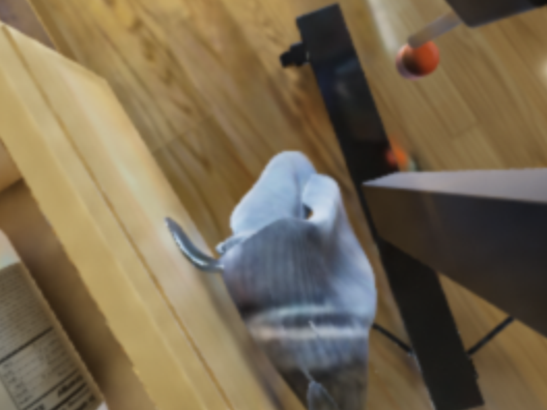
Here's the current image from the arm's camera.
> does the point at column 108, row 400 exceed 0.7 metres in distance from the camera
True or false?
false
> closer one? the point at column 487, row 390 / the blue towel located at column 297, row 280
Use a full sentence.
Out of the point at column 487, row 390 and the blue towel located at column 297, row 280, closest to the camera is the blue towel located at column 297, row 280.
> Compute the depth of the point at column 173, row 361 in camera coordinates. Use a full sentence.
The depth at the point at column 173, row 361 is 0.184 metres.
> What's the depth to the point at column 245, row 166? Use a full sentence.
From where the picture was taken, the point at column 245, row 166 is about 1.038 metres away.
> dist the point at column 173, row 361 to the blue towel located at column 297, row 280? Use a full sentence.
The direct distance between the point at column 173, row 361 and the blue towel located at column 297, row 280 works out to 0.071 metres.
